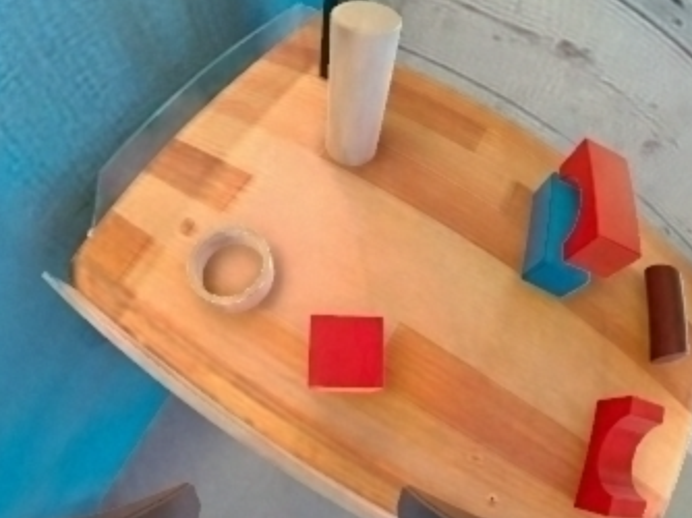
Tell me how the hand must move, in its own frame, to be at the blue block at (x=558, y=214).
Right by 130 millimeters, up by 59 millimeters, forward by 105 millimeters.
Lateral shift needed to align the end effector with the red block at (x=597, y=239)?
Right by 126 millimeters.
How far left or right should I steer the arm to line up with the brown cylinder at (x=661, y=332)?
Right by 208 millimeters.
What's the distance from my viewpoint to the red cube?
142 millimeters.
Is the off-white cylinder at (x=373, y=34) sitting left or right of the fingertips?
Right.
